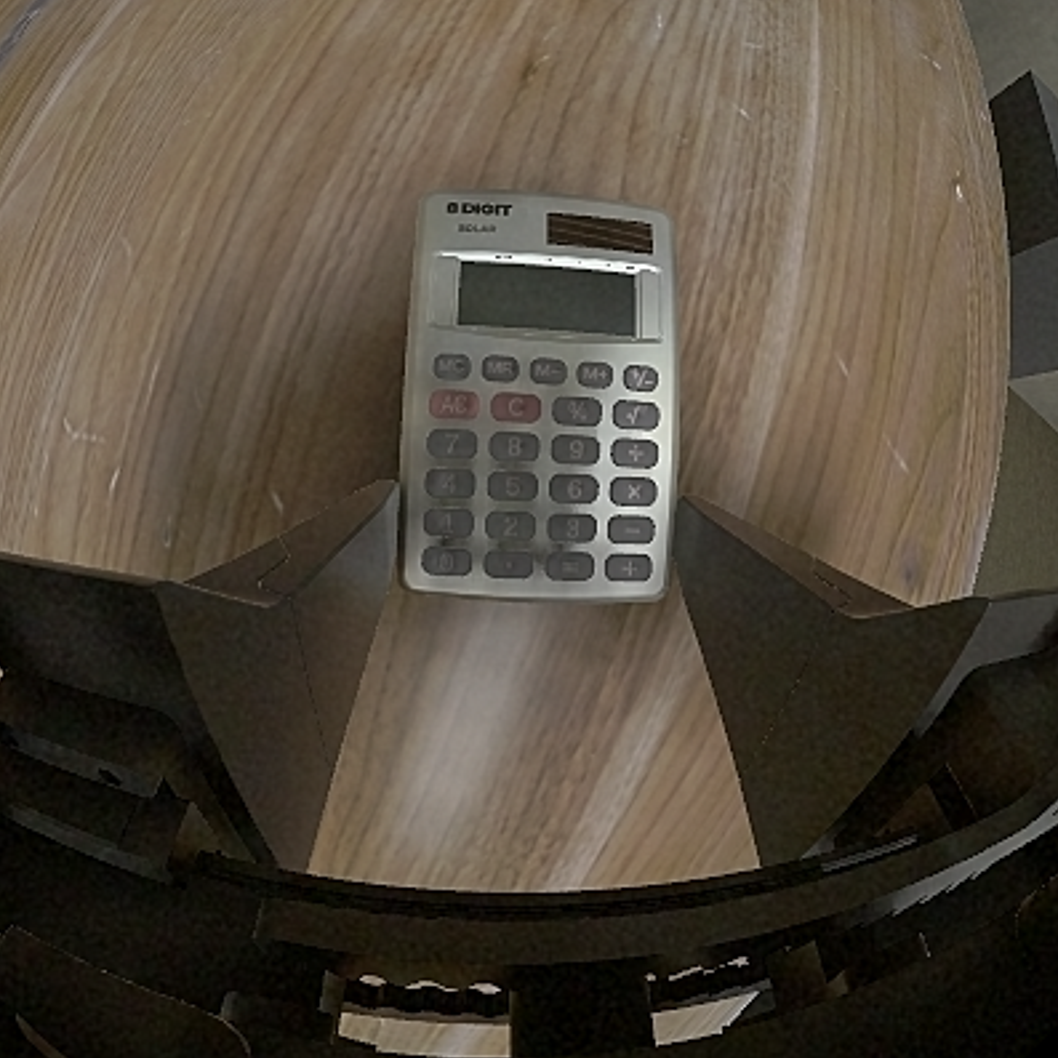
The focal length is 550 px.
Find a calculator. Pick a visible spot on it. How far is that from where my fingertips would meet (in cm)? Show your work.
Where the fingertips would meet: pixel (530, 512), depth ≈ 11.0 cm
Calculator: pixel (595, 297), depth ≈ 10.7 cm
Ahead = object depth − fingertip depth = 10.7 − 11.0 = -0.3 cm
Right of the fingertips ≈ 1.4 cm
Down from the fingertips ≈ -4.5 cm
Total distance = √(ahead² + right² + down²) = √((-0.3)² + 1.4² + (-4.5)²) = 4.7 cm
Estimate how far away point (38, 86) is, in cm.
13.4
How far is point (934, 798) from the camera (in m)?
0.036
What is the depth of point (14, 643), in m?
0.039
